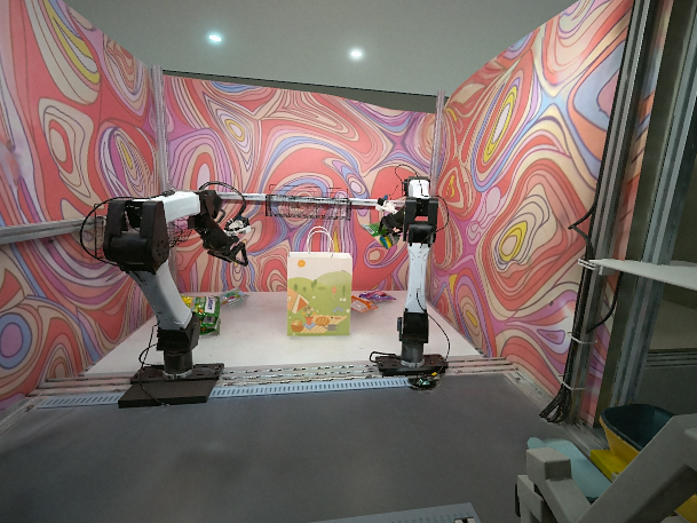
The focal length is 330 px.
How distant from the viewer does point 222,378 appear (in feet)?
2.884

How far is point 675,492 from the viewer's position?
22.0 centimetres

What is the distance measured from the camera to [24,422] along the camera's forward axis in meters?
0.715

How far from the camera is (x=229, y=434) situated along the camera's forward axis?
0.679 m

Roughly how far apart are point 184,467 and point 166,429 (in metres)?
0.125

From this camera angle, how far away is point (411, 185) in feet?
3.421

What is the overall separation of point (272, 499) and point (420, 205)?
72.2 cm

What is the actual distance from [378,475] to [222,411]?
1.230 ft

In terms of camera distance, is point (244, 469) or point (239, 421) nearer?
point (244, 469)

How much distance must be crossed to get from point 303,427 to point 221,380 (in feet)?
0.950

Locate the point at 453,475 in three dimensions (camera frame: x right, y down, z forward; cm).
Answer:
(19.1, 38.3, 57.4)

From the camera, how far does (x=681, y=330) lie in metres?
1.226

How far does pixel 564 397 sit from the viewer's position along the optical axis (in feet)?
2.303

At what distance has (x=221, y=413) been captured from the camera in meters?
0.741

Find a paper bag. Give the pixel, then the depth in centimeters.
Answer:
[327, 298], 109.4 centimeters

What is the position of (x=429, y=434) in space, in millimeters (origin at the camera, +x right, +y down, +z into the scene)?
(173, 361, 675)

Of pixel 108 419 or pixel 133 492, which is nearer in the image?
pixel 133 492

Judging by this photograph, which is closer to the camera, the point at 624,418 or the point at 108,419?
the point at 624,418
